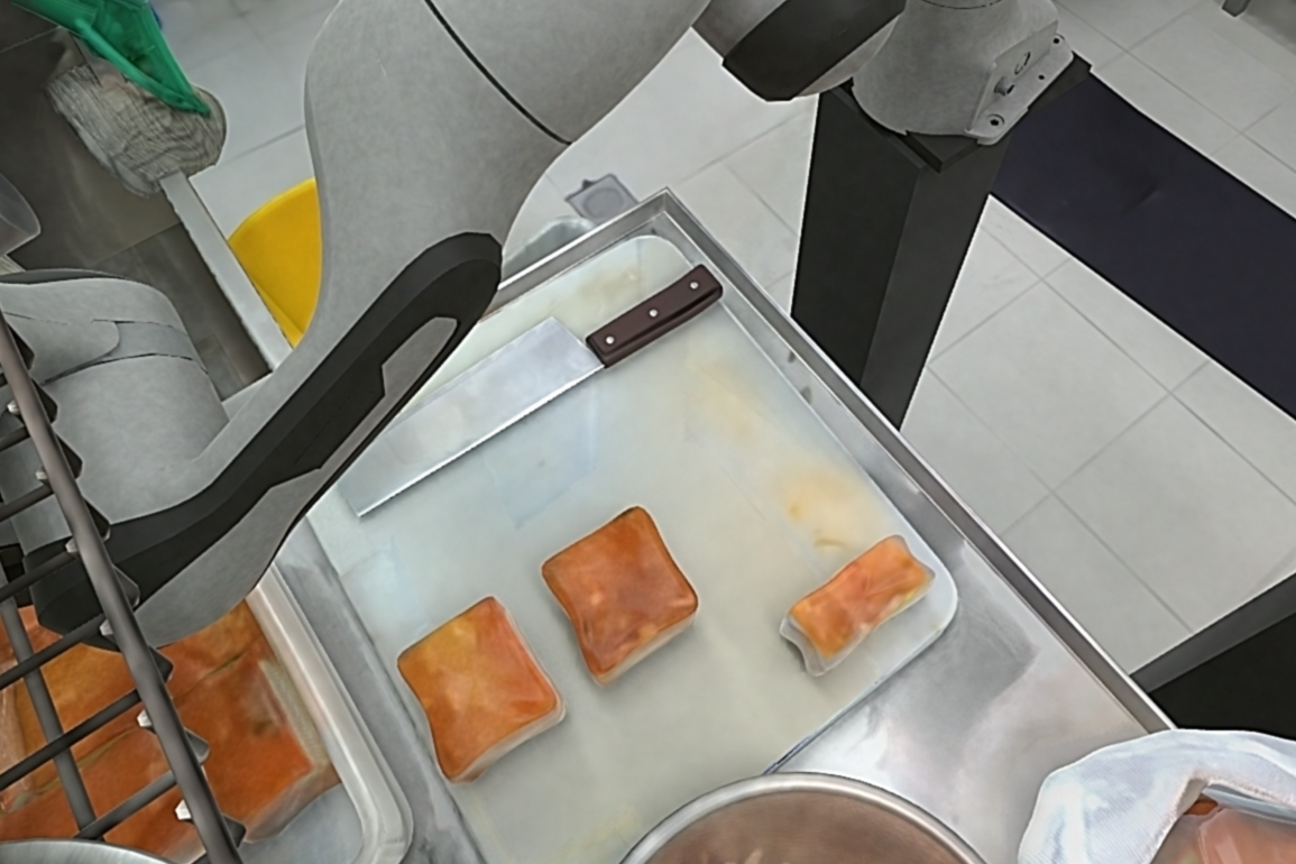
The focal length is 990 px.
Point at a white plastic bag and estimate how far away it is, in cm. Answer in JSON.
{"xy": [1096, 817], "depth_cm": 53.8}
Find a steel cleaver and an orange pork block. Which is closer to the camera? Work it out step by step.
Steel cleaver: at (488, 393), depth ≈ 74.9 cm
Orange pork block: at (651, 600), depth ≈ 61.8 cm
Comparison: 61.8 < 74.9
Closer: orange pork block
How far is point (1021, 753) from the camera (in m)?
0.648
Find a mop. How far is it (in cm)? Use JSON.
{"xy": [110, 120], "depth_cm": 110.6}
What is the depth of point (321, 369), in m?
0.405
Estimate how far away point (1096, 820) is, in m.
0.536
